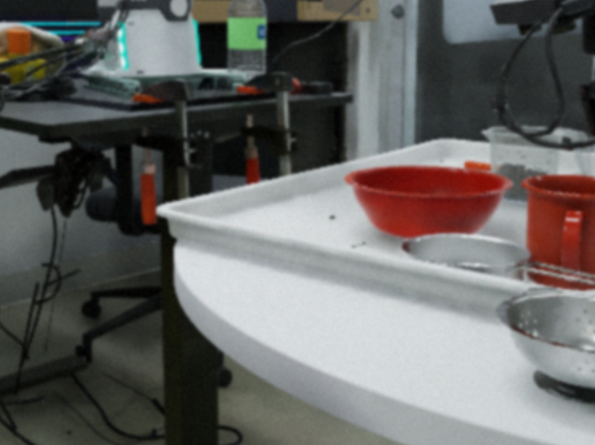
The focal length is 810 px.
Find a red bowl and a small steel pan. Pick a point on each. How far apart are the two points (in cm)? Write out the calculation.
Red bowl: pixel (447, 200), depth: about 75.0 cm
Small steel pan: pixel (507, 257), depth: about 68.6 cm
Difference across the image: about 5.3 cm
Depth difference = 75.0 - 68.6 = 6.4 cm
Total distance = sqrt(difference across the image^2 + depth difference^2) = sqrt(5.3^2 + 6.4^2) = 8.3 cm
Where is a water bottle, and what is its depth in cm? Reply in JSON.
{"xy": [251, 55], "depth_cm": 142.0}
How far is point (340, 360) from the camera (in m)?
0.530
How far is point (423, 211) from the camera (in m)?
0.756
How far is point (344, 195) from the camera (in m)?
1.022
